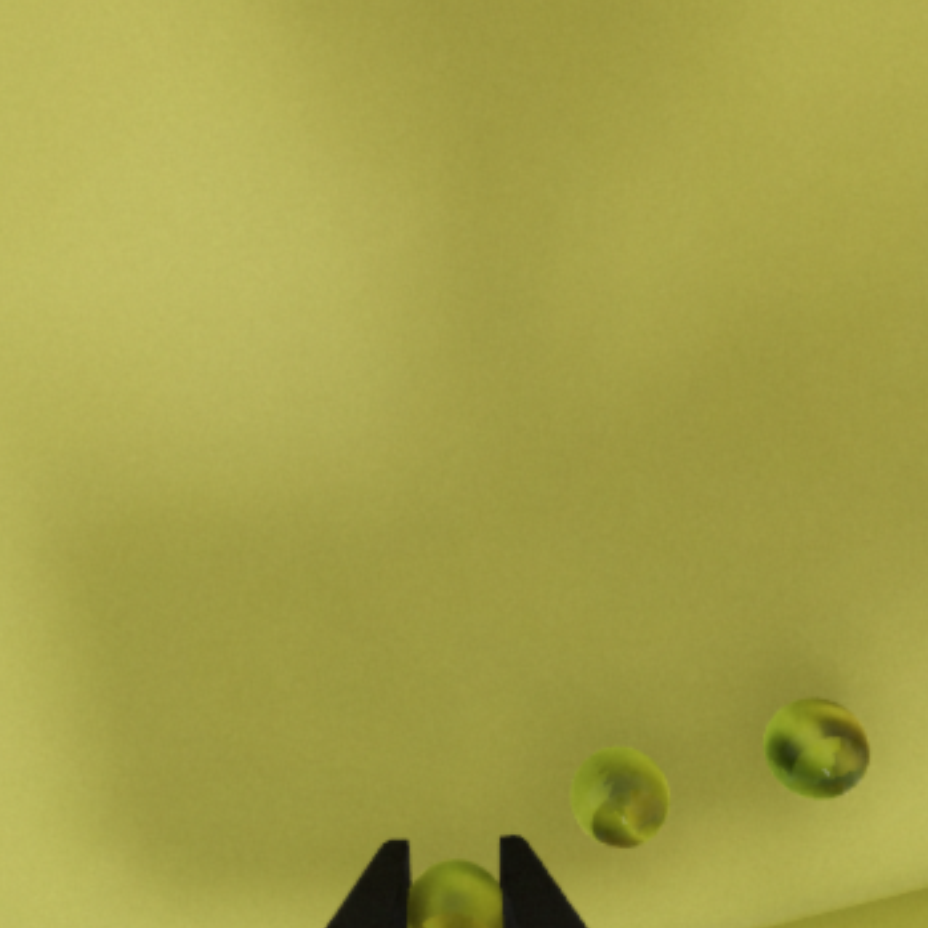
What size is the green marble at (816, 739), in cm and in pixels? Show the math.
Physical span ~ 1.3 cm
Opposite edges: (816, 696), (816, 800)
Span in pixels = 800 - 696 = 104 px
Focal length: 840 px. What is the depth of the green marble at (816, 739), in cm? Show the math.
Distance = focal length * physical span / span in pixels = 840 * 1.3 / 104 = 10.5 cm
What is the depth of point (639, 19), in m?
0.082
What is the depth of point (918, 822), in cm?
12.6
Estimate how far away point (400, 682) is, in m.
0.111
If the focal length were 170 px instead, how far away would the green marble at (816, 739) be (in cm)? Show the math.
Distance = focal length * physical span / span in pixels = 170 * 1.3 / 104 = 2.1 cm
